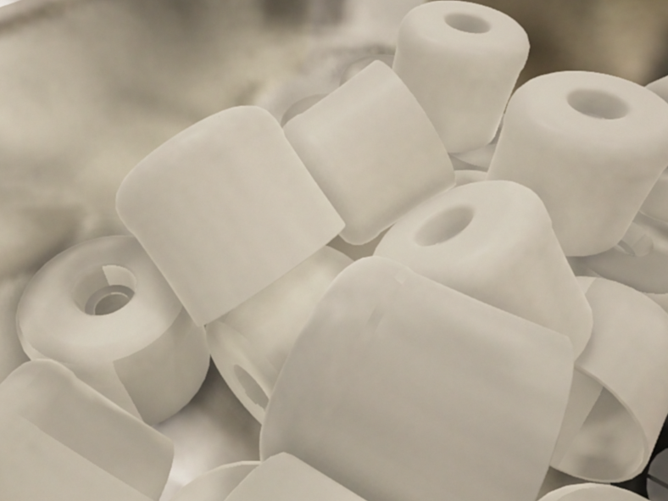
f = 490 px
Would you say the white cap at (226, 213) sits under 0.079 m away from the camera?
A) Yes
B) No
-> B) No
Need to know how much deeper pixel (631, 114) is than pixel (214, 205).
A) 0.069 m
B) 0.212 m
C) 0.121 m
D) 0.039 m
-> D) 0.039 m
Along the optical axis, what's the offset from pixel (94, 401) to pixel (267, 301)?
A) 0.024 m
B) 0.050 m
-> A) 0.024 m
Is it the case that pixel (354, 475) is closer to the camera than pixel (642, 475)?
A) No
B) Yes
-> B) Yes
How far is pixel (561, 413) from where the picture was taken?
A) 0.084 m
B) 0.049 m
C) 0.143 m
-> A) 0.084 m
